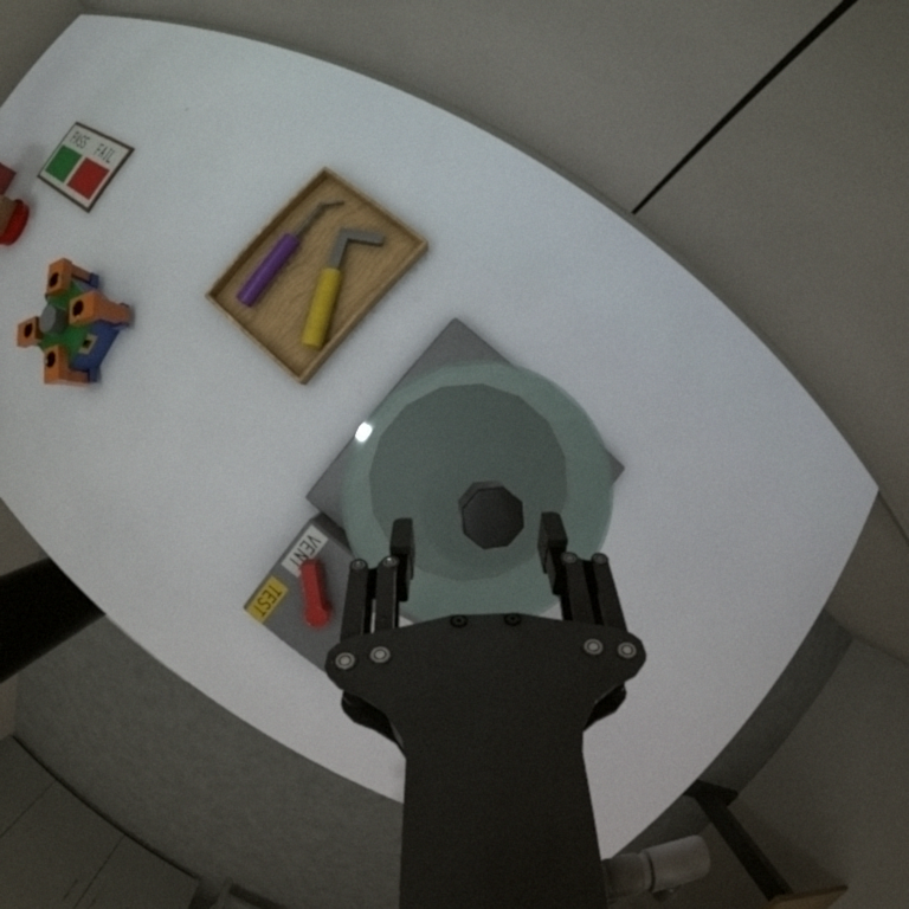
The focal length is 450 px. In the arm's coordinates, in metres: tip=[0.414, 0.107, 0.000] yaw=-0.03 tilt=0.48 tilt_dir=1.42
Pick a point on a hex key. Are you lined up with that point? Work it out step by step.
Hex key: at (308, 339)
Spot straight below the gripper: (470, 517)
Error right in the picture ≈ -0.106 m
Error up in the picture ≈ 0.114 m
Picture right, in the arm's axes = (cos(yaw), sin(yaw)) = (cos(-0.03), sin(-0.03)) = (1.000, -0.030)
Picture up, in the arm's axes = (-sin(yaw), cos(yaw)) = (0.030, 1.000)
Move = error right × picture right + error up × picture up = -0.106 × (1.000, -0.030) + 0.114 × (0.030, 1.000) = (-0.103, 0.117) m
New position = tip + move = (0.414, 0.107) + (-0.103, 0.117) = (0.311, 0.224) m
Length of the move = √((-0.103)² + 0.117²) = 0.156 m
Lined up (within 0.02 m)? 0.156 ≥ 0.02, so no
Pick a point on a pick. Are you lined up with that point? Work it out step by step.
Pick: at (269, 271)
Spot straight below the gripper: (470, 517)
Error right in the picture ≈ -0.142 m
Error up in the picture ≈ 0.175 m
Picture right, in the arm's axes = (cos(yaw), sin(yaw)) = (cos(-0.03), sin(-0.03)) = (1.000, -0.030)
Picture up, in the arm's axes = (-sin(yaw), cos(yaw)) = (0.030, 1.000)
Move = error right × picture right + error up × picture up = -0.142 × (1.000, -0.030) + 0.175 × (0.030, 1.000) = (-0.137, 0.179) m
New position = tip + move = (0.414, 0.107) + (-0.137, 0.179) = (0.277, 0.286) m
Length of the move = √((-0.137)² + 0.179²) = 0.225 m
Lined up (within 0.02 m)? 0.225 ≥ 0.02, so no
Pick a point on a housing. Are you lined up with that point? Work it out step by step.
Housing: at (58, 277)
Spot straight below the gripper: (470, 517)
Error right in the picture ≈ -0.354 m
Error up in the picture ≈ 0.198 m
Picture right, in the arm's axes = (cos(yaw), sin(yaw)) = (cos(-0.03), sin(-0.03)) = (1.000, -0.030)
Picture up, in the arm's axes = (-sin(yaw), cos(yaw)) = (0.030, 1.000)
Move = error right × picture right + error up × picture up = -0.354 × (1.000, -0.030) + 0.198 × (0.030, 1.000) = (-0.348, 0.209) m
New position = tip + move = (0.414, 0.107) + (-0.348, 0.209) = (0.066, 0.316) m
Length of the move = √((-0.348)² + 0.209²) = 0.406 m
Lined up (within 0.02 m)? 0.406 ≥ 0.02, so no
